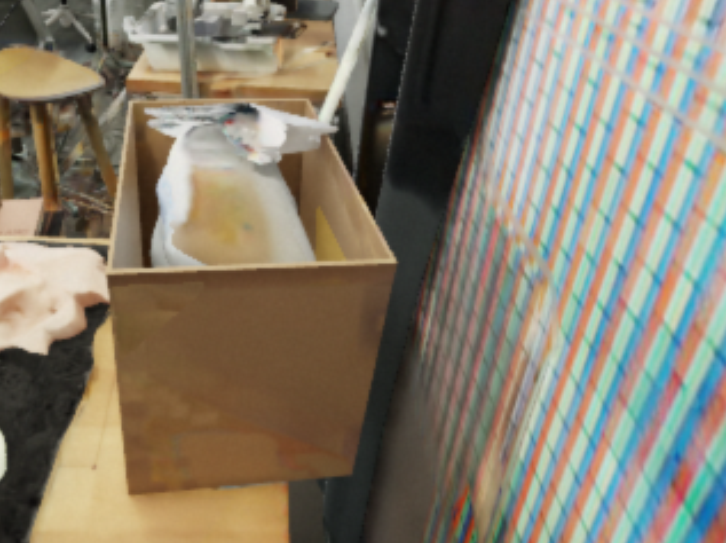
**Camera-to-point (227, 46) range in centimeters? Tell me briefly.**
The estimated depth of point (227, 46) from the camera is 156 cm.

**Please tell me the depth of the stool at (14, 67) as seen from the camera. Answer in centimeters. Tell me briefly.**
The camera is separated from the stool at (14, 67) by 194 cm.

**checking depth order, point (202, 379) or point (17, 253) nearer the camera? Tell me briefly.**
Checking point (202, 379) against point (17, 253), the one with less depth is point (202, 379).

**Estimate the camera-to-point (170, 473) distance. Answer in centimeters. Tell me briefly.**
Point (170, 473) sits 77 cm from the camera.

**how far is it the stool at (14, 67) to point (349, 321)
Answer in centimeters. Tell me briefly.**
Point (349, 321) lies at a distance from the stool at (14, 67) of about 178 cm.

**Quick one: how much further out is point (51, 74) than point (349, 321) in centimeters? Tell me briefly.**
From the camera, point (51, 74) is more distant than point (349, 321) by 125 cm.

